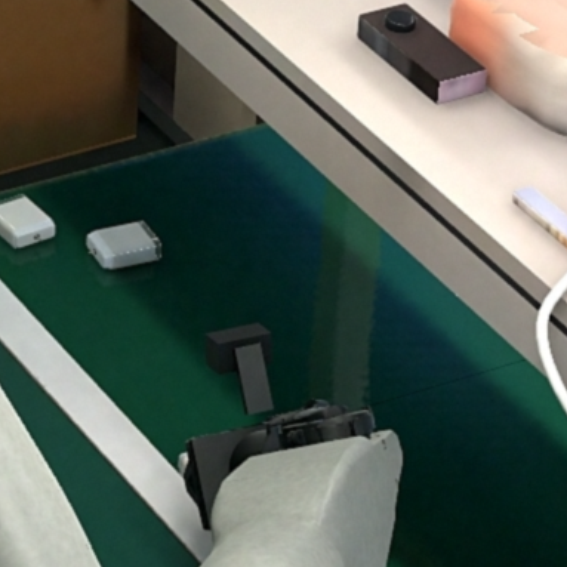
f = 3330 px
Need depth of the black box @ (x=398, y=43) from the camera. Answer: 2.26 meters
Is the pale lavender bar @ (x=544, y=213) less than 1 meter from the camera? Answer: no
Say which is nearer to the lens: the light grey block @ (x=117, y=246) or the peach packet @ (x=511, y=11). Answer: the peach packet
